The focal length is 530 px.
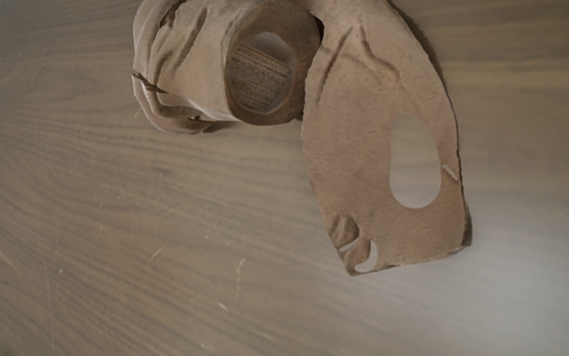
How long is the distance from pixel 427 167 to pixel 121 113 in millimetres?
223

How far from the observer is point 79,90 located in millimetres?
385

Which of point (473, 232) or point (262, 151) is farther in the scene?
point (262, 151)

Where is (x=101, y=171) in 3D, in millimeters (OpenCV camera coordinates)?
(-123, -5, 353)

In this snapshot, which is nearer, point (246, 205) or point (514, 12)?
point (514, 12)

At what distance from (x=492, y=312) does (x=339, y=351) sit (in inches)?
2.57

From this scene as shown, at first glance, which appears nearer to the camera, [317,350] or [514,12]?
[514,12]

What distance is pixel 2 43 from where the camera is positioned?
515 millimetres

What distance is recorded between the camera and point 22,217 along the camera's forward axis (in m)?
0.447

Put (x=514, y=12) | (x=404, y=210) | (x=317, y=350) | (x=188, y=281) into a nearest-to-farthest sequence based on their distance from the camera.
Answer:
(x=514, y=12) → (x=404, y=210) → (x=317, y=350) → (x=188, y=281)

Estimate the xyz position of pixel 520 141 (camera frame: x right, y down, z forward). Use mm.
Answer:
(73, -11, 161)

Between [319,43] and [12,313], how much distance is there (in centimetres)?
37.8

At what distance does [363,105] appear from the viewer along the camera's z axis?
19.9 cm

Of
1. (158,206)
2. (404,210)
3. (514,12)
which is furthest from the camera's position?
(158,206)

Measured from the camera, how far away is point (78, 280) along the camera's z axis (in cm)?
36.7

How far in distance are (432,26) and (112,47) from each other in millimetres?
241

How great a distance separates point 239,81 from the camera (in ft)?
0.673

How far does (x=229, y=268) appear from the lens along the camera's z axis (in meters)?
0.255

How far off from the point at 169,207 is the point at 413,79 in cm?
16.3

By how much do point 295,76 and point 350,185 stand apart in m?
0.052

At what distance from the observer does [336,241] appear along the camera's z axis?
0.677ft

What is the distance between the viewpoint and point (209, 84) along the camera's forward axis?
0.647ft

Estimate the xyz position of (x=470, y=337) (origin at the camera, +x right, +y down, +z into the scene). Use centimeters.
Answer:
(6.0, 5.1, 16.9)
